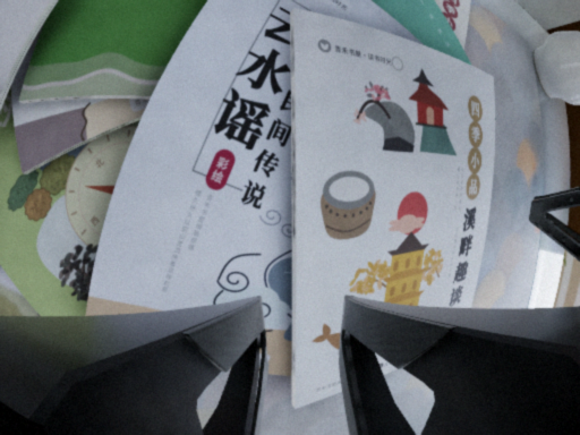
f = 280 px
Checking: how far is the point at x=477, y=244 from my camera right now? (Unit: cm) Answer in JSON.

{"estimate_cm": 19}

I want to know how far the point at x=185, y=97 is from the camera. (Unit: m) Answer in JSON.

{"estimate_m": 0.11}

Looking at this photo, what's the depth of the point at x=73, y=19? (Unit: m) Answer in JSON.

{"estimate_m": 0.09}

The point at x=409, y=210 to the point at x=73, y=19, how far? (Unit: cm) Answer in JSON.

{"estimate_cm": 22}

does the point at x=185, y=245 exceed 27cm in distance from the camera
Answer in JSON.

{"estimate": false}

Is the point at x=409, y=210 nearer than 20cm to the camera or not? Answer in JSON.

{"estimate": true}

